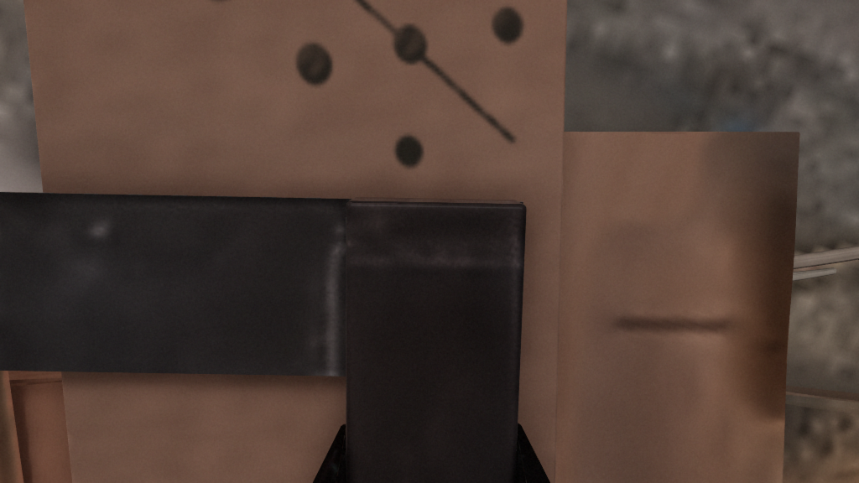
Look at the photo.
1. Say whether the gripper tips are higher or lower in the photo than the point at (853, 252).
Lower.
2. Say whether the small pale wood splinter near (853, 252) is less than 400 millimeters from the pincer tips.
Yep.
